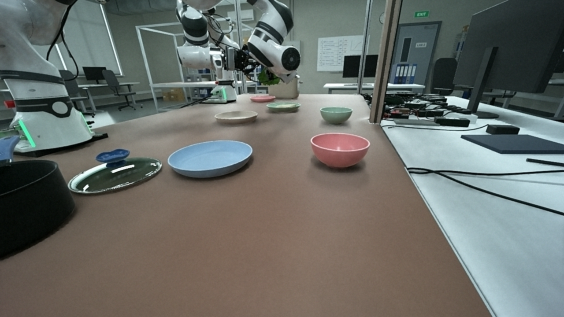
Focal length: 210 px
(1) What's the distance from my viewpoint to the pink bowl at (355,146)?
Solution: About 52.4 centimetres.
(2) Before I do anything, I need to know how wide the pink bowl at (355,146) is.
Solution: About 11.9 centimetres.
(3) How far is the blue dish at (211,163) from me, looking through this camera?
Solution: About 51.9 centimetres.
